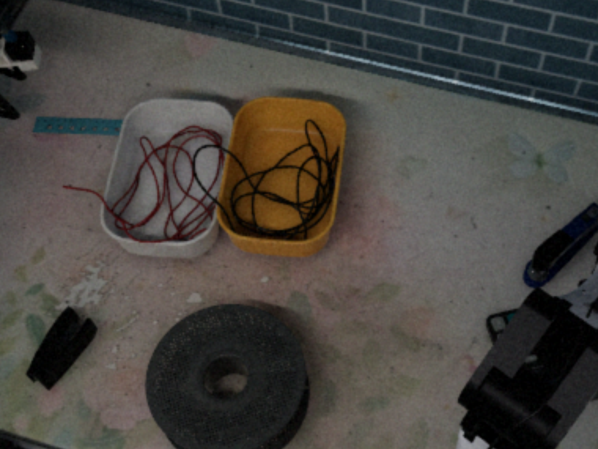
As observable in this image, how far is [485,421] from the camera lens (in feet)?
2.389

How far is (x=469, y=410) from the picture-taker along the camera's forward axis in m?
0.728

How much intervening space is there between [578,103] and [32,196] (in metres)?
0.843

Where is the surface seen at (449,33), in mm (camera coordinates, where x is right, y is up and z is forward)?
(227, 287, 1305)

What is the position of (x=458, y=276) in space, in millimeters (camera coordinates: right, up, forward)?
(223, -72, 1188)

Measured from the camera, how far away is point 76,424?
3.688 feet

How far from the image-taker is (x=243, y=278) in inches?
47.79

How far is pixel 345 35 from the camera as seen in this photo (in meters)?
1.392

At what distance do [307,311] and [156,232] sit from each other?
0.834ft

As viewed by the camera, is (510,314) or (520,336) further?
(510,314)

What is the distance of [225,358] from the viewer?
109.0 cm

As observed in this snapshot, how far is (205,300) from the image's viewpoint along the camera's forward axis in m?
1.201

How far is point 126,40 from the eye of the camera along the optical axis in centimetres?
145.6

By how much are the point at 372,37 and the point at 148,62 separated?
362mm

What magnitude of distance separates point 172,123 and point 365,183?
0.310m

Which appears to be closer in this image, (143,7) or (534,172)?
(534,172)
